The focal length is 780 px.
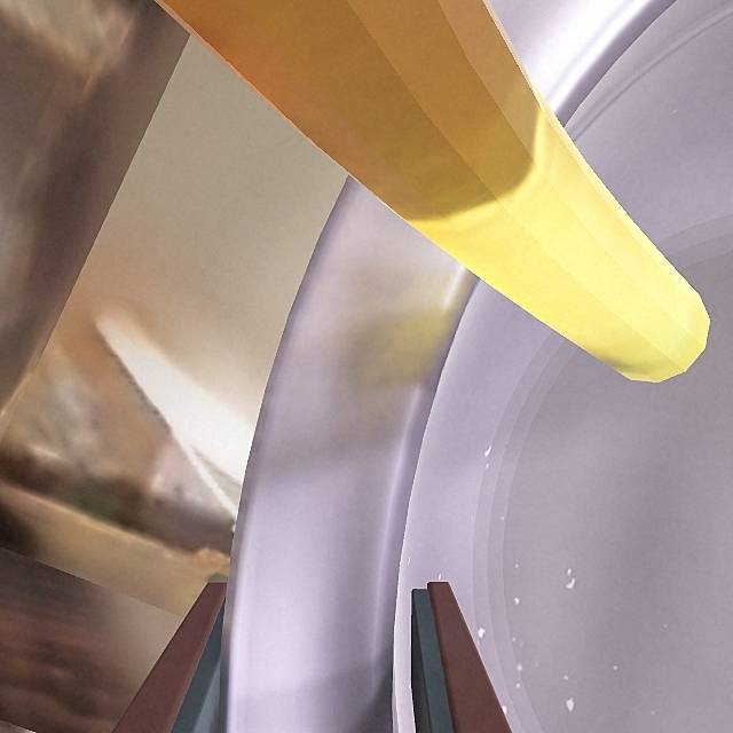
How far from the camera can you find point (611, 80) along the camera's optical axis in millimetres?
170

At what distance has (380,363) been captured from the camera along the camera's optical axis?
12.8 centimetres

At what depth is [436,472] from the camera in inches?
9.61

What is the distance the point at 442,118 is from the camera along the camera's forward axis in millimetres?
60

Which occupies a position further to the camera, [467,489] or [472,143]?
[467,489]

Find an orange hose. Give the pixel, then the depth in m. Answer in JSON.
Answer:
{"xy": [433, 117], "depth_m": 0.059}

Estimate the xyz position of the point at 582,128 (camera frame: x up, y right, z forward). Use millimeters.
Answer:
(55, 50, 181)

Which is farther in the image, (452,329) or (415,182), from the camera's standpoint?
(452,329)

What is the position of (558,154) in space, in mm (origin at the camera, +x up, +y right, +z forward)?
(21, 19, 79)

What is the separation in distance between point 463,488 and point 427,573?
32 millimetres

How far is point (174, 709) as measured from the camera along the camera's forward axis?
4.22 inches

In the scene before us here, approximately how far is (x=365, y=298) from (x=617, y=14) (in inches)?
2.72

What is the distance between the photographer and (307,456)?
125 millimetres

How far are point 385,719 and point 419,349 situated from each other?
60mm

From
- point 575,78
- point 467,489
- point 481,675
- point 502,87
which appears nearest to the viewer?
point 502,87

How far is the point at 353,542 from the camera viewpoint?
12.4 centimetres

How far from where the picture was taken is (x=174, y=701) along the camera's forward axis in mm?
109
